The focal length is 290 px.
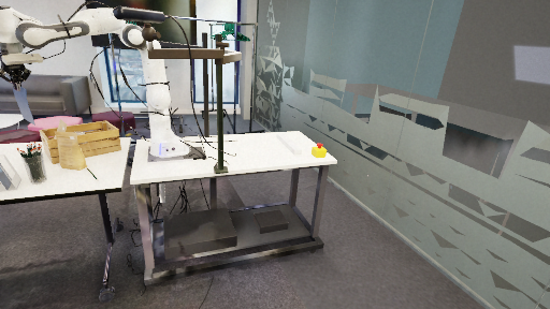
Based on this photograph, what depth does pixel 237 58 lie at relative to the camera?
1.12 m

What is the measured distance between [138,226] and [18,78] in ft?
4.39

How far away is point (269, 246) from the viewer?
218.0 cm

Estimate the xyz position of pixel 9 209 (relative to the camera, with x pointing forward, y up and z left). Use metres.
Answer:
(2.373, -0.452, 2.172)

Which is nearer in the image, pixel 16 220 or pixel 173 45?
pixel 173 45

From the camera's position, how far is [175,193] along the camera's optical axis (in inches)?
109.49

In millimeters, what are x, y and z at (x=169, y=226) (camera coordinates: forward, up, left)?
(2022, -505, 736)

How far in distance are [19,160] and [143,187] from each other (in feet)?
2.42

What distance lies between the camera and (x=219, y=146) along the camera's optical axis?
61.01 inches

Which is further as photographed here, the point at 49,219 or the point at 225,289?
the point at 49,219

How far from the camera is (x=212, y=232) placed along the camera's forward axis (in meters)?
2.00

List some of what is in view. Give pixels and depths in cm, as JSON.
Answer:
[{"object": "clear pencil holder", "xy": [33, 174], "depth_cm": 135.5}]

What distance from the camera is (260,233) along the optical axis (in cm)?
215.4

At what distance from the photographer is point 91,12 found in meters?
1.31

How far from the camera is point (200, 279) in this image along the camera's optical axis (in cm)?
184.5

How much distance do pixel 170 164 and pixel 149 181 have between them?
18.2 centimetres

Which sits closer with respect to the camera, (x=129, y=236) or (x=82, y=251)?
(x=82, y=251)

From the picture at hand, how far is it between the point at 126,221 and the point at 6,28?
157.1 centimetres
